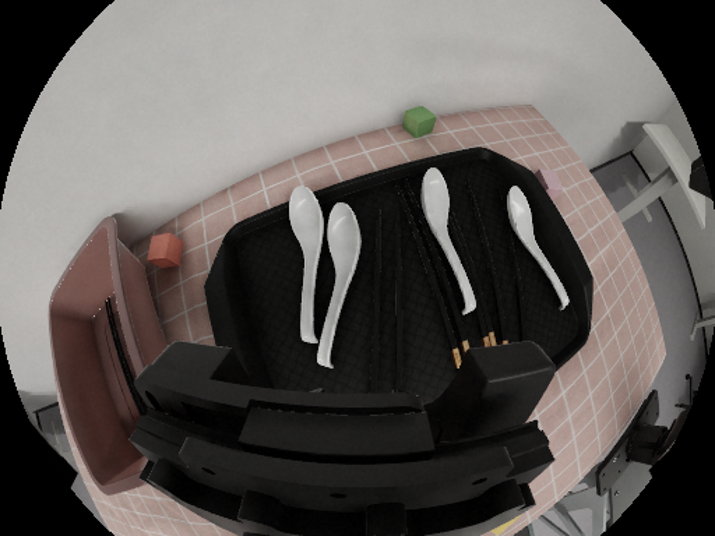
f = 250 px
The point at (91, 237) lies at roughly 7.4 inches from the camera.
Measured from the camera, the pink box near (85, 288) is 8.2 inches away.
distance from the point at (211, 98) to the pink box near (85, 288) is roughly 12.9 inches
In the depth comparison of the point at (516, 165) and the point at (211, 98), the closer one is the point at (211, 98).
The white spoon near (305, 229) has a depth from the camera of 10.5 inches.
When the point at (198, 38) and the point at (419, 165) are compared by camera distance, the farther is the point at (419, 165).
